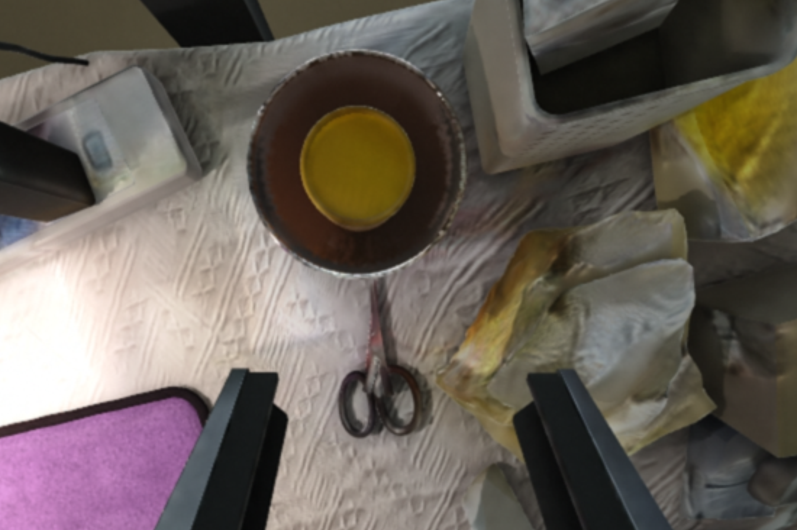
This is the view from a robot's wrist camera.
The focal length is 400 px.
What is the forward (approach-axis) distance from the jaw tips to the white power strip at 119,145? Answer in inches. 7.2 inches
I need the distance between the fingertips and the white pointed sheet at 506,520. Answer in inches. 8.5 inches
How much approach distance remains between the fingertips and the white perforated basket at 709,23? Answer in inches. 5.7 inches
By how much, and which way, is the black charger at 12,178 off to the side of the gripper? Answer in inches. left: 7.3 inches
Project the fingertip-to-black charger at 12,178 vector onto the approach axis: how long is it? Answer in inches. 4.6 inches
